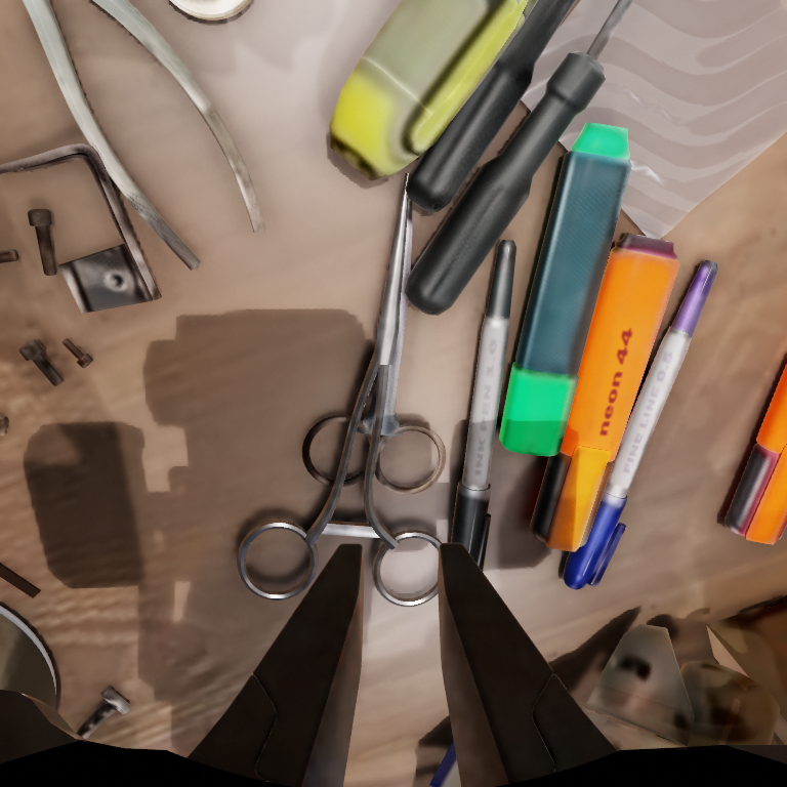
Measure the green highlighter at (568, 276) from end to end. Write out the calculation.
Real size: about 11.6 cm
Edge pixels: (524, 453), (607, 125)
Apparent size = sqrt((607 - 524)^2 + (453 - 125)^2) = 338 px
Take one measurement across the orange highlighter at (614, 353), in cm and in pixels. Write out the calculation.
Real size: about 12.2 cm
Edge pixels: (553, 548), (651, 237)
Apparent size = sqrt((651 - 553)^2 + (548 - 237)^2) = 326 px
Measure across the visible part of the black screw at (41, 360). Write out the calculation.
Real size: about 1.7 cm
Edge pixels: (24, 343), (62, 381)
Apparent size = sqrt((62 - 24)^2 + (381 - 343)^2) = 54 px
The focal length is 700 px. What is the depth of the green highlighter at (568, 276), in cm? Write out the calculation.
Distance from the camera = focal length * real size / apparent size = 700 * 11.6 / 338 = 24.0 cm
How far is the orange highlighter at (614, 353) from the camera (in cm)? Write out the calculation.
Distance from the camera = focal length * real size / apparent size = 700 * 12.2 / 326 = 26.2 cm
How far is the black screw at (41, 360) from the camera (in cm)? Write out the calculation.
Distance from the camera = focal length * real size / apparent size = 700 * 1.7 / 54 = 22.0 cm
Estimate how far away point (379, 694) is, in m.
0.31
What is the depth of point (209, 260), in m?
0.24
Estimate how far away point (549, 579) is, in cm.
30.2
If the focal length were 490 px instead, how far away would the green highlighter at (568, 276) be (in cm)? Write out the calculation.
Distance from the camera = focal length * real size / apparent size = 490 * 11.6 / 338 = 16.8 cm
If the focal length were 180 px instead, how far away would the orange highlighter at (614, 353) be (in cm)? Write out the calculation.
Distance from the camera = focal length * real size / apparent size = 180 * 12.2 / 326 = 6.7 cm
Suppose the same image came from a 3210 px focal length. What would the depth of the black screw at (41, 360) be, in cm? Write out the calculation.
Distance from the camera = focal length * real size / apparent size = 3210 * 1.7 / 54 = 101.1 cm
